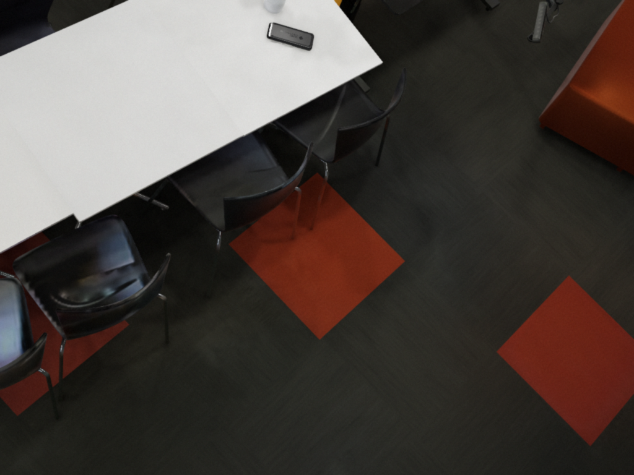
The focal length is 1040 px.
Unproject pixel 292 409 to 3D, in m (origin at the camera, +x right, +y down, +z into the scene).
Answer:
(-0.108, 0.756, 4.565)

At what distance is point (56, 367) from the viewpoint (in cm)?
437.8

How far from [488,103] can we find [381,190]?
856 millimetres

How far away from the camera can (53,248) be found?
4.100 metres

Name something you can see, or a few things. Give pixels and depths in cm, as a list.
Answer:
- chair (239, 179): 444.5 cm
- black rectangular slab (277, 29): 446.4 cm

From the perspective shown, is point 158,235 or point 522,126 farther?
point 522,126

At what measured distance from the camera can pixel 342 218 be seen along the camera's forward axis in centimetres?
502.1

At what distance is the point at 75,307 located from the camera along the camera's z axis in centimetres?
403.5

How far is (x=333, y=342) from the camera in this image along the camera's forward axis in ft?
15.559

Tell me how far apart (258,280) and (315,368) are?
48.3 centimetres

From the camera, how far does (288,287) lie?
4798mm

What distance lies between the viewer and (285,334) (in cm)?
470.0

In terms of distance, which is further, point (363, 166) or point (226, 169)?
point (363, 166)

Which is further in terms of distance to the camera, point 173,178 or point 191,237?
point 191,237

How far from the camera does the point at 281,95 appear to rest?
435.7 centimetres

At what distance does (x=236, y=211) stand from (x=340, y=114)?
852 millimetres

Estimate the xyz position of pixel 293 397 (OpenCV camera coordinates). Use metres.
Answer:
(-0.103, 0.711, 4.587)

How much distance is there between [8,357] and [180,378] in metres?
0.840
